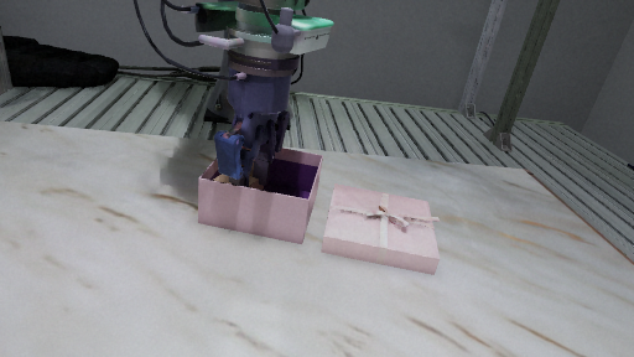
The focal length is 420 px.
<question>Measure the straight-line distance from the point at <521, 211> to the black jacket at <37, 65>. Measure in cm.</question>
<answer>Roughly 102.1 cm in a straight line.</answer>
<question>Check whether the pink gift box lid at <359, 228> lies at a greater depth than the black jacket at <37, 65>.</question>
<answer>No.</answer>
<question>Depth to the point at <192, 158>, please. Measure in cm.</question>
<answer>Its depth is about 73.6 cm.</answer>
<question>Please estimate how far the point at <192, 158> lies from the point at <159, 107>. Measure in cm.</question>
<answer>I'd say 27.0 cm.</answer>
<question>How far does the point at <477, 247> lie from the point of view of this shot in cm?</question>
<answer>61.9 cm.</answer>
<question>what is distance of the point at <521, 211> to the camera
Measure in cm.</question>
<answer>The camera is 74.0 cm from the point at <521, 211>.</answer>
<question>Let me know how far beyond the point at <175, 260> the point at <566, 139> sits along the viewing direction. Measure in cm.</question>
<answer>Roughly 66.8 cm.</answer>
